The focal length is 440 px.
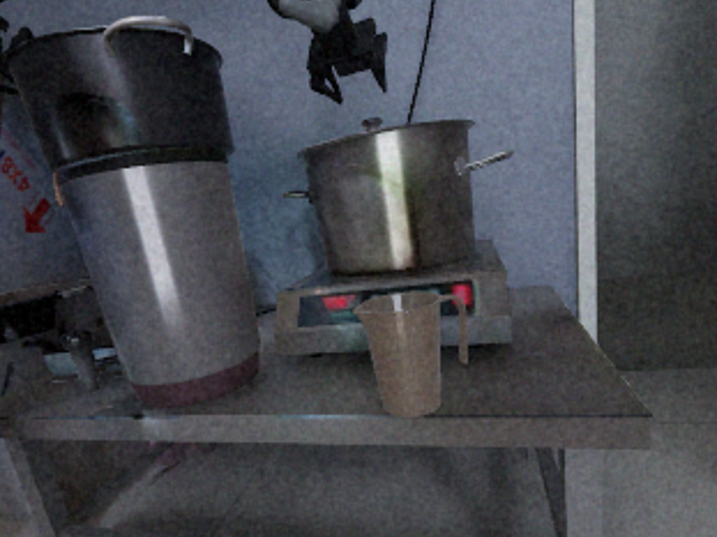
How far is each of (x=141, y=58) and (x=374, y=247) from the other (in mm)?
406

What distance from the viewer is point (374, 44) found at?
702 mm

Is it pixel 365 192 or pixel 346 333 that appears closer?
pixel 346 333

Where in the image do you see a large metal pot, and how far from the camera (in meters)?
(116,74), 0.512 meters

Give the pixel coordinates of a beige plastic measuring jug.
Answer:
(416, 323)

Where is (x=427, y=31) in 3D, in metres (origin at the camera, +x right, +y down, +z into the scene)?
(0.134, -0.464, 0.967)

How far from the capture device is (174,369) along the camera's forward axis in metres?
0.578

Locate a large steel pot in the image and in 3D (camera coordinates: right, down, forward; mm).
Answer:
(386, 224), at (42, -64, 732)

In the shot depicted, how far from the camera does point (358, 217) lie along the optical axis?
743 millimetres

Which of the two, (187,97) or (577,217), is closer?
(187,97)

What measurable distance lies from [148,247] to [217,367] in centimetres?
18.5

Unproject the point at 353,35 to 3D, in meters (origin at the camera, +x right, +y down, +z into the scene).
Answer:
(-0.009, -0.322, 0.675)

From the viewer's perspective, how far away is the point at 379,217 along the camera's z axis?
732 mm

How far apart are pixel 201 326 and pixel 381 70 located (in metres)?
0.452

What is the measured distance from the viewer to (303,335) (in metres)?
0.690

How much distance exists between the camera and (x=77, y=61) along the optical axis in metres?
0.500

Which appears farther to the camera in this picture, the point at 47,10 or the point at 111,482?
the point at 47,10

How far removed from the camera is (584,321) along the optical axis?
982 mm

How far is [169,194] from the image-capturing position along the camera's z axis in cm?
55.7

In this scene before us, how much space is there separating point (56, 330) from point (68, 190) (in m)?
0.587

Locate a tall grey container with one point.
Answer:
(144, 254)
